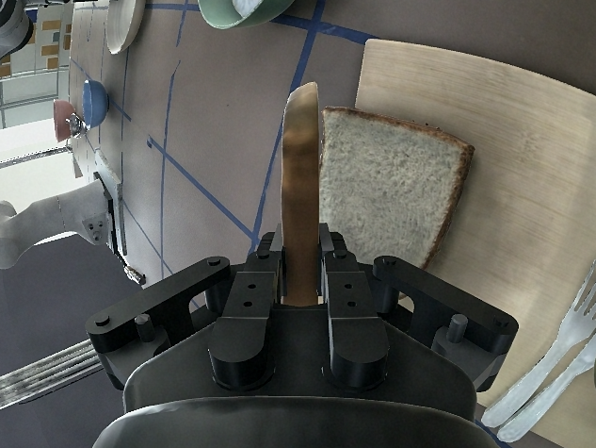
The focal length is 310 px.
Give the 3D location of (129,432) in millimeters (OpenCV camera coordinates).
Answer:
(-19, 24, 26)

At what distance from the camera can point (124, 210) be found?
72.5 centimetres

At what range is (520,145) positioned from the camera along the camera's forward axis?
5.62 inches

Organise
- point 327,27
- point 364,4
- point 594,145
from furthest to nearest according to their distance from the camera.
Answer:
point 327,27
point 364,4
point 594,145

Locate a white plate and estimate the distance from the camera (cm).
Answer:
(125,24), 47.5 cm

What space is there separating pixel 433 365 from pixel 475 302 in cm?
3.2

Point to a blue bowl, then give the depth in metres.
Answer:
(98,110), 0.603 metres

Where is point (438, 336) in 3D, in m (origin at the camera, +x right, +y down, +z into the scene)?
(0.041, 0.033, 0.080)

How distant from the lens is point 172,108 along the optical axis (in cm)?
41.8

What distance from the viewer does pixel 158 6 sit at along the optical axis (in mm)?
386

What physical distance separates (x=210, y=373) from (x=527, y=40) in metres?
0.229

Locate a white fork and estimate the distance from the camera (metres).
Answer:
[571,328], 0.136 metres

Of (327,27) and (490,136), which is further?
(327,27)

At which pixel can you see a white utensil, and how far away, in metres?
(527, 417), 0.160 metres

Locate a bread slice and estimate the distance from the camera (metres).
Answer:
(297, 242), 0.127 metres

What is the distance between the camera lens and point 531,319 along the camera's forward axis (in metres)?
0.158

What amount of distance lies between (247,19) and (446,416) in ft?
0.847

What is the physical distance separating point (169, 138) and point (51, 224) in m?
0.515

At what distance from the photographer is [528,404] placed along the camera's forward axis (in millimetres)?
160

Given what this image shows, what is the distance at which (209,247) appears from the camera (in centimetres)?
44.3

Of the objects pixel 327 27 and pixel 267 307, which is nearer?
pixel 267 307

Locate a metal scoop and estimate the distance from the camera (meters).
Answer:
(75, 123), 0.941 meters

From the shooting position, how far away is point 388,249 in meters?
0.209
